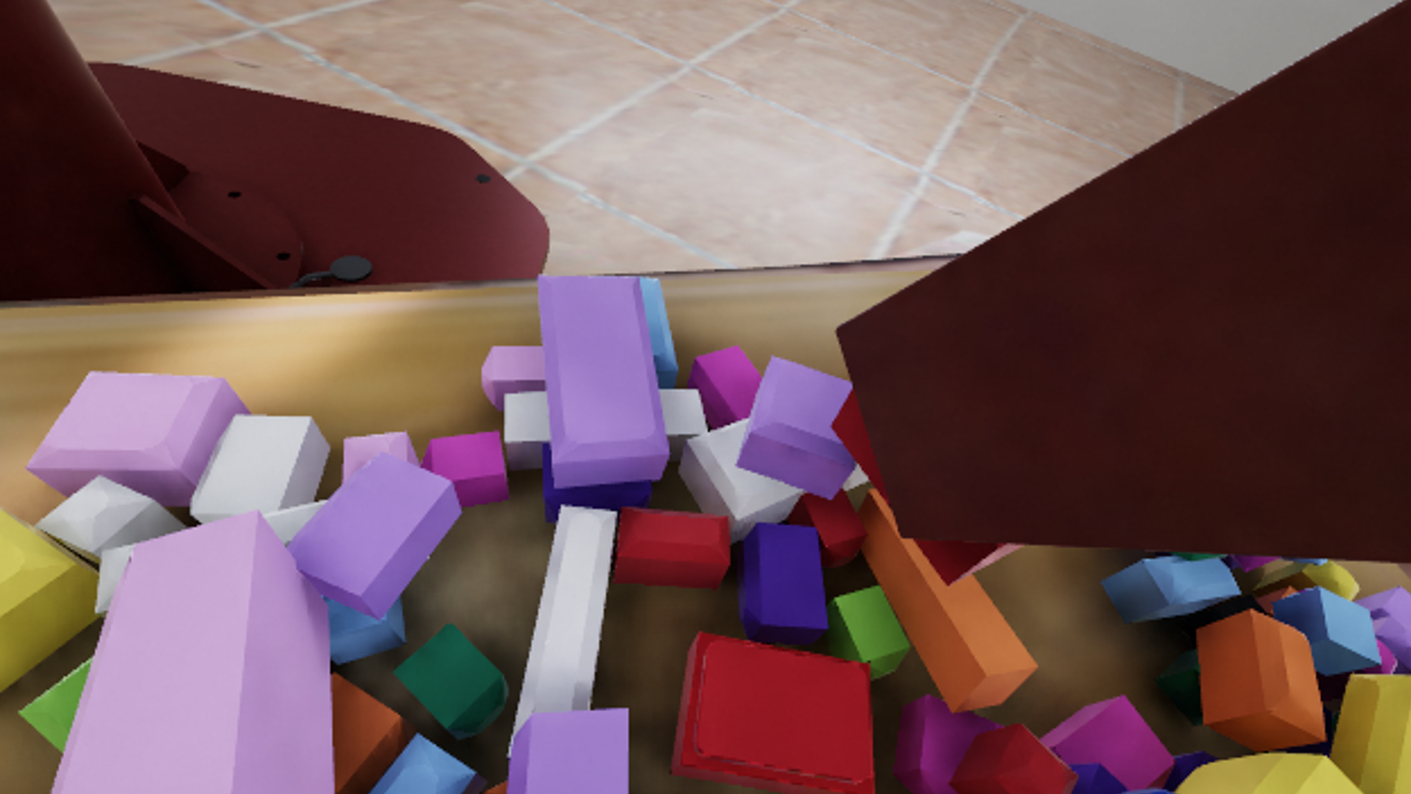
- true width of the purple toy brick @ (783, 562): 1.3 centimetres
- the pink toy brick @ (211, 722) or the red toy brick @ (998, 770) nearer camera: the pink toy brick
- the pink toy brick @ (211, 722) distance from the red toy brick @ (998, 770): 7.4 centimetres
- the purple toy brick @ (783, 562) z distance from camera: 8.5 centimetres
